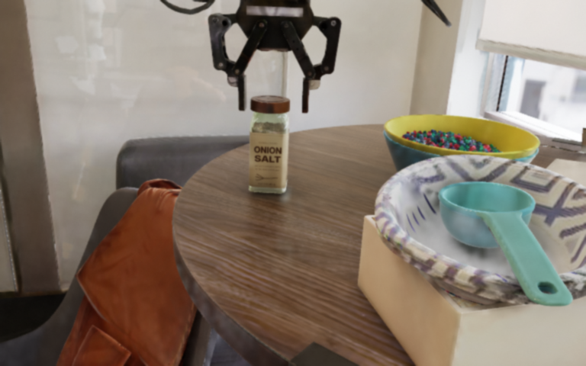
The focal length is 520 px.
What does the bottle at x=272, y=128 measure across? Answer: 4.4cm.
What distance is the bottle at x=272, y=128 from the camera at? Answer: 57.6cm.
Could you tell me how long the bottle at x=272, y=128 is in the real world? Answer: 9.2cm.
